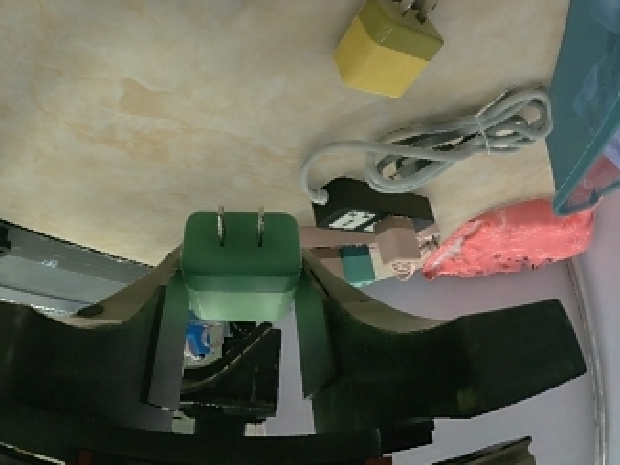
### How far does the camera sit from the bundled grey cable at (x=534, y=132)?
about 23.8 cm

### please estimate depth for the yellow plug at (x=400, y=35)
about 14.0 cm

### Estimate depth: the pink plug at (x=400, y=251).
about 33.0 cm

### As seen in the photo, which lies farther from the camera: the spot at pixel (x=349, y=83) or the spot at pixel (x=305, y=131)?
the spot at pixel (x=305, y=131)

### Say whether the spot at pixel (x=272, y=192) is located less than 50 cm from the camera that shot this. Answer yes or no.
yes

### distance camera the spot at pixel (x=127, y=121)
about 19.1 cm

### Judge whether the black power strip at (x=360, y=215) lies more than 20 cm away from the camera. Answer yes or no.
yes

